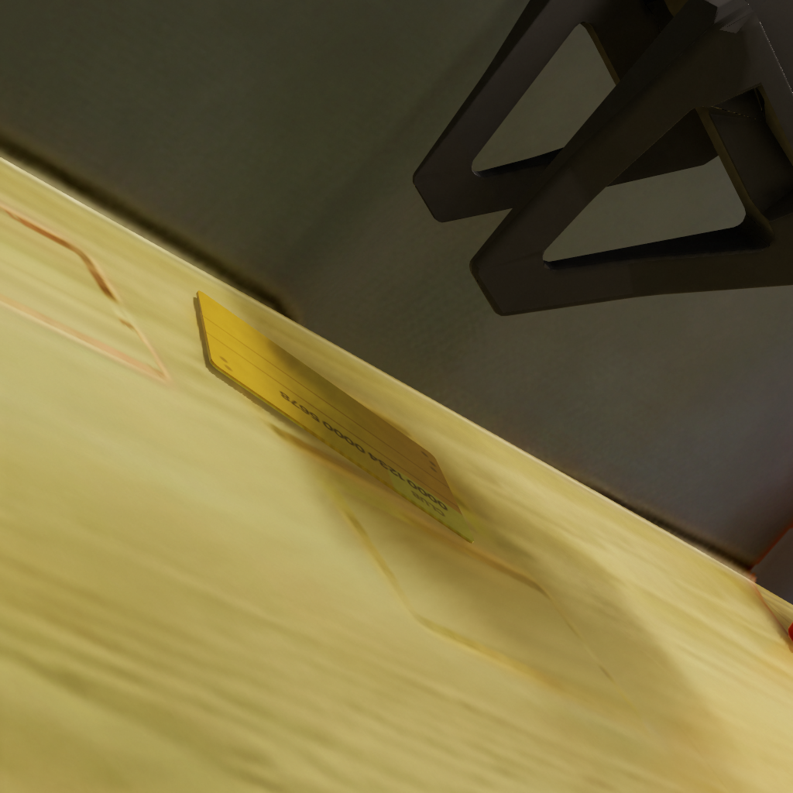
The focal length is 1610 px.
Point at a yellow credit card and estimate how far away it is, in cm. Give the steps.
Location: (249, 348)
Edges: (202, 325), (458, 506)
Span in pixels = √((458 − 202)² + (506 − 325)²) = 314 px
Actual span ≈ 8.7 cm
Depth = focal length × actual span ÷ span in pixels = 1610 × 8.7 ÷ 314 = 44.6 cm
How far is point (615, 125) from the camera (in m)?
0.335
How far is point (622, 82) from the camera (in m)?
0.340
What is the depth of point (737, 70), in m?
0.324
